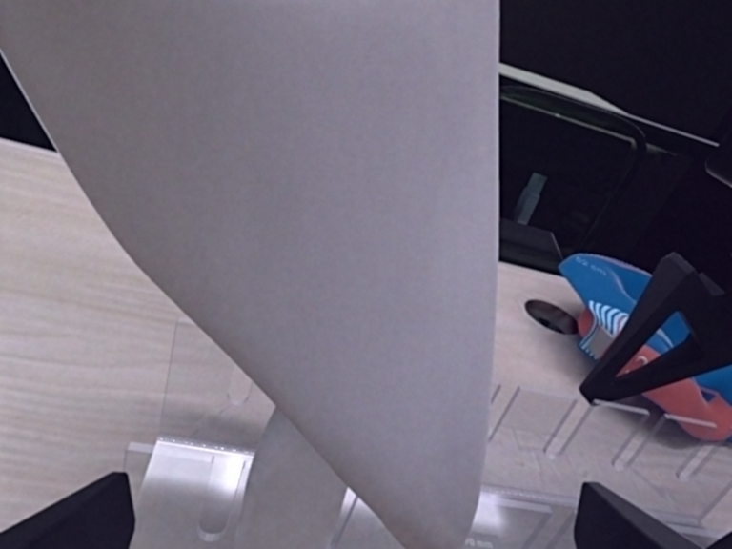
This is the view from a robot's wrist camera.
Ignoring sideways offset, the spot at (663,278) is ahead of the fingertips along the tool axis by 15.2 centimetres.
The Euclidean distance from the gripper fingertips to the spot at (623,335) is 19.7 centimetres.
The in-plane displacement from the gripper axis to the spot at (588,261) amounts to 18.9 centimetres right and 7.5 centimetres down.
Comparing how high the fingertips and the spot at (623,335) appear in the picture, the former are lower.
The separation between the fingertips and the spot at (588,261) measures 41.4 centimetres.
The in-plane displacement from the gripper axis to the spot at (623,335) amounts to 12.3 centimetres right and 3.8 centimetres down.
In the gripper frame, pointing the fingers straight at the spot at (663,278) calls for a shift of 13.8 centimetres right and 1.0 centimetres down.
